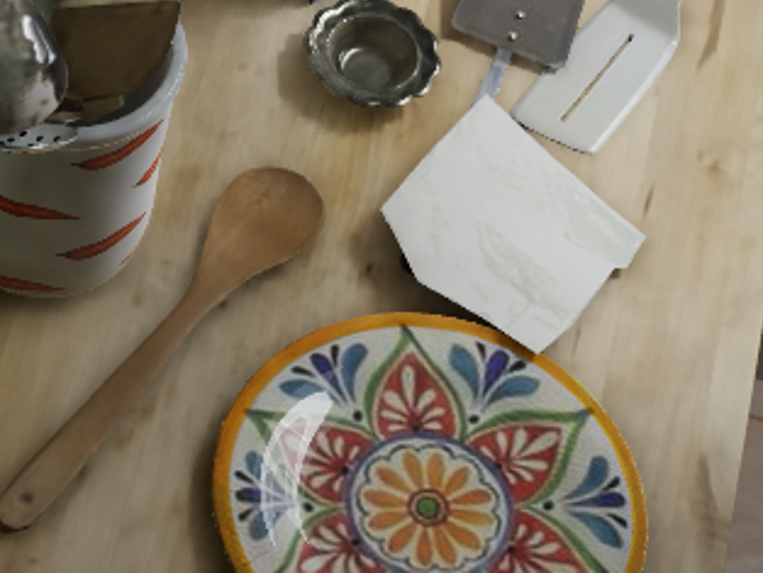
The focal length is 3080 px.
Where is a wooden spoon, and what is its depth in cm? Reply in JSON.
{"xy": [288, 213], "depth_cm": 198.3}
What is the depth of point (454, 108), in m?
2.061
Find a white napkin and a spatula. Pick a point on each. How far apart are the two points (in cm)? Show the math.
White napkin: pixel (479, 235), depth: about 197.6 cm
Spatula: pixel (596, 123), depth: about 206.8 cm
Offset in the image plane: about 11.2 cm
Depth offset = 206.8 - 197.6 = 9.2 cm
Straight-line distance = sqrt(offset in the image plane^2 + depth offset^2) = sqrt(11.2^2 + 9.2^2) = 14.5 cm
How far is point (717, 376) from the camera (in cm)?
196.4
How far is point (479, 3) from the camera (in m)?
2.095
